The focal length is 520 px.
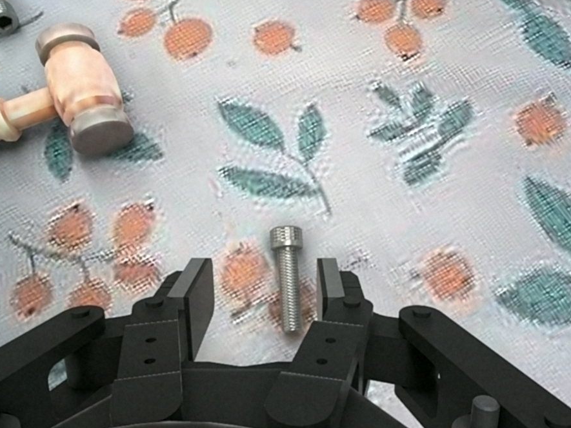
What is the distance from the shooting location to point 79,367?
0.454 feet

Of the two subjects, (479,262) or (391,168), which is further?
(391,168)

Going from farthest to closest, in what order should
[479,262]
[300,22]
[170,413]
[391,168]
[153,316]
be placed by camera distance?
[300,22] > [391,168] > [479,262] > [153,316] > [170,413]

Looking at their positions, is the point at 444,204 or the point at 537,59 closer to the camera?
the point at 444,204

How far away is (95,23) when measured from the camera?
309mm

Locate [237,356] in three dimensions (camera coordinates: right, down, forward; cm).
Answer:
(-2.3, 6.7, 24.4)

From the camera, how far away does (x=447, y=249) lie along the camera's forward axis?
253mm

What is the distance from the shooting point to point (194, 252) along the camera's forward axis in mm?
260

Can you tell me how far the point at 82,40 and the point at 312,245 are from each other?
0.517 ft

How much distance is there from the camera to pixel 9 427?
0.107 meters

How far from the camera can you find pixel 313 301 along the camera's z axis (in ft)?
0.820

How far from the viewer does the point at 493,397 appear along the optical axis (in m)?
0.102

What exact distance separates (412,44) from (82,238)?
20.3 centimetres

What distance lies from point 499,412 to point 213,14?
0.271 metres

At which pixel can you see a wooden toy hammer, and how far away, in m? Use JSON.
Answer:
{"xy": [85, 100], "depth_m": 0.258}

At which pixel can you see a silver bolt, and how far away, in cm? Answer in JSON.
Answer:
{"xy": [288, 245], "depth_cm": 24.4}

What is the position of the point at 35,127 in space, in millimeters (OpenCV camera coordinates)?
(-135, -46, 289)

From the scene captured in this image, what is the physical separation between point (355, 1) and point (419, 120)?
8.3 cm

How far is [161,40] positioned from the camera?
11.93 inches
